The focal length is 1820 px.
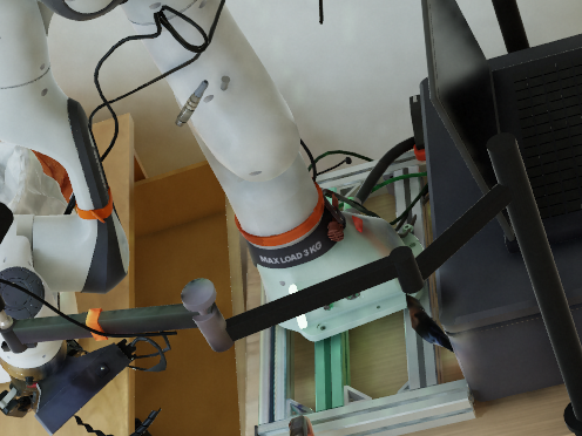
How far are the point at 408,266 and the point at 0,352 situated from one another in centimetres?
59.2

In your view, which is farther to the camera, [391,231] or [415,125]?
[415,125]

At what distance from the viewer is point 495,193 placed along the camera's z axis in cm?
197.7

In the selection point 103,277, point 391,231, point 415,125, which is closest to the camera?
point 103,277

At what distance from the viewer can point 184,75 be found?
2.177 m

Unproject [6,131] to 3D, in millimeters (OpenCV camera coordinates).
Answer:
(-330, -100, 2105)

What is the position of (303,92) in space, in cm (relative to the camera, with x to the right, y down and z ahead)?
(2.0, -21.0, 304.6)

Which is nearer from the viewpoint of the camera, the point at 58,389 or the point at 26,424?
the point at 58,389

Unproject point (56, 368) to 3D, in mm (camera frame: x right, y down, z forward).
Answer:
(-295, 190, 2283)

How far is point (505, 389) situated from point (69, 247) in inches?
22.36

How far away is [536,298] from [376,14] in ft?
3.162

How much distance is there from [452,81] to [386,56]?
2.744 feet

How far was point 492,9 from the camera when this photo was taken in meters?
2.961

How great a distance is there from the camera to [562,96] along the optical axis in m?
2.377

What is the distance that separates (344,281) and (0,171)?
0.762 m

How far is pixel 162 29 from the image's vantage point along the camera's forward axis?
2138 millimetres

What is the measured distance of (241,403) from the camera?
2463 mm

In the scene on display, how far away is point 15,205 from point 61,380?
249 millimetres

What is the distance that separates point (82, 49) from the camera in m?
2.971

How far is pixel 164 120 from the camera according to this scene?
307.0 centimetres

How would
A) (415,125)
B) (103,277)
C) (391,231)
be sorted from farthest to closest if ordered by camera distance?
(415,125) > (391,231) > (103,277)

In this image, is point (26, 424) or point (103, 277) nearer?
point (103, 277)

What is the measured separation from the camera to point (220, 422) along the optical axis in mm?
2699
